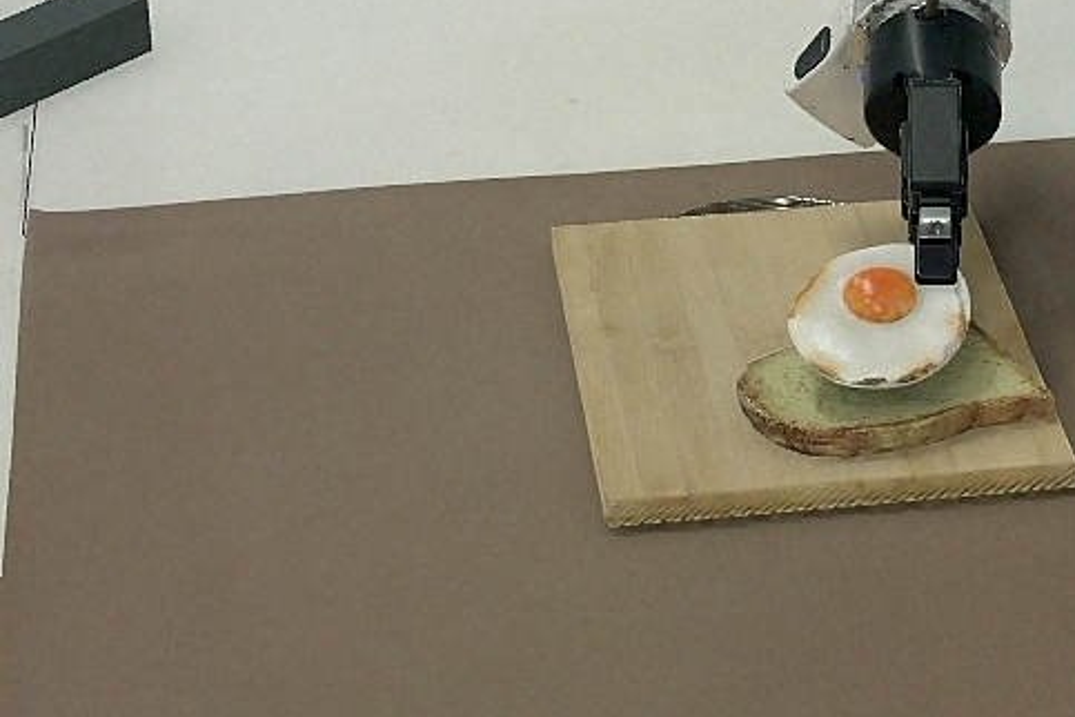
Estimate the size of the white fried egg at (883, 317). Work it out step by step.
True size ≈ 9.3 cm
Endpoints: (787, 317), (969, 317)
Apparent size = 969 - 787 = 182 px
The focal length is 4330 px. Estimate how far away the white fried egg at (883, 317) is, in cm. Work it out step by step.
Distance from the camera = focal length * true size / apparent size = 4330 * 9.3 / 182 = 221.3 cm
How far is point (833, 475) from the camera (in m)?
2.170
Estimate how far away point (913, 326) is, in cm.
221.3
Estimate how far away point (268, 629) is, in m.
2.068
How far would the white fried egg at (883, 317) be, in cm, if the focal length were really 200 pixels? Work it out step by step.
Distance from the camera = focal length * true size / apparent size = 200 * 9.3 / 182 = 10.2 cm
